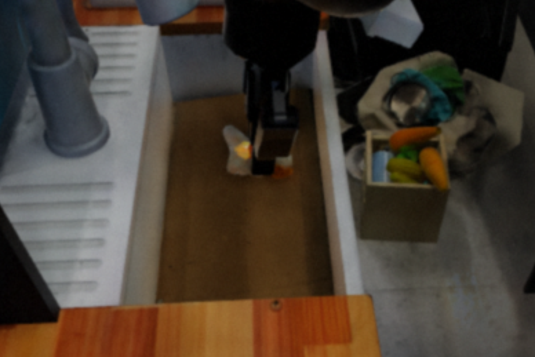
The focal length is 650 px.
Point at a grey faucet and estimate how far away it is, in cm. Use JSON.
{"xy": [48, 33], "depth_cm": 43.2}
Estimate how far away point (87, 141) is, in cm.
49.6
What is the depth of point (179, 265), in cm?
55.9
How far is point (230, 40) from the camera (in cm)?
49.1
